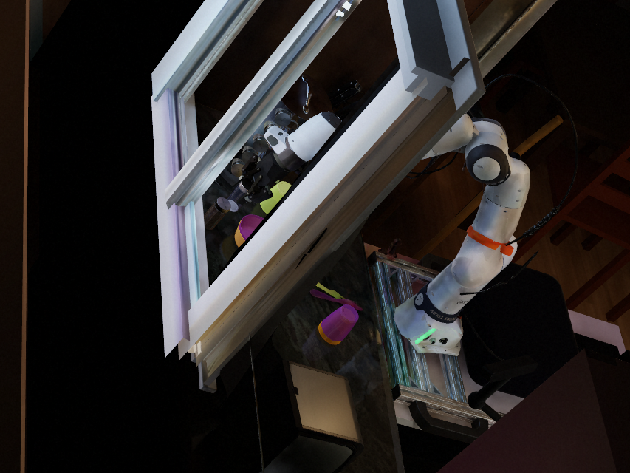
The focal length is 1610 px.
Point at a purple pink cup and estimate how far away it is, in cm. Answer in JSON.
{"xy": [334, 329], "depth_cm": 429.1}
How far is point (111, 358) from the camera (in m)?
4.393
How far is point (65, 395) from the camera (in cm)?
460.4
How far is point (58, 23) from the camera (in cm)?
563.7
